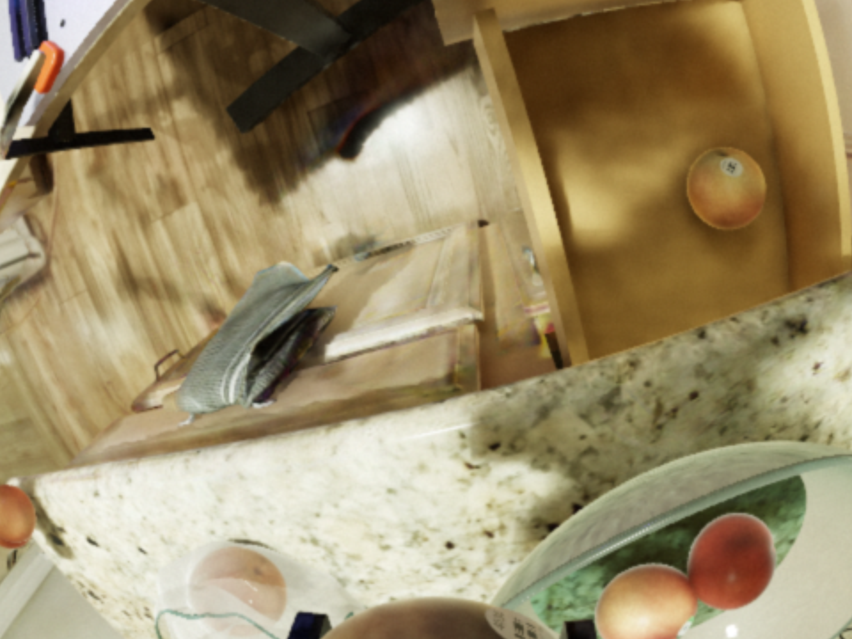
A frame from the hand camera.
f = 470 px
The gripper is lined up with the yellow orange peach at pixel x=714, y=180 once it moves 0.191 metres right and 0.108 metres up.
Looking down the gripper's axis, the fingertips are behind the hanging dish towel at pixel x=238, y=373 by 0.273 metres.
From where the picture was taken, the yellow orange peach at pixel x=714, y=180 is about 0.318 metres away.
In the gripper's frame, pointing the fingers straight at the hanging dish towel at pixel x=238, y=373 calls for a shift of 0.198 metres left and 0.059 metres down.
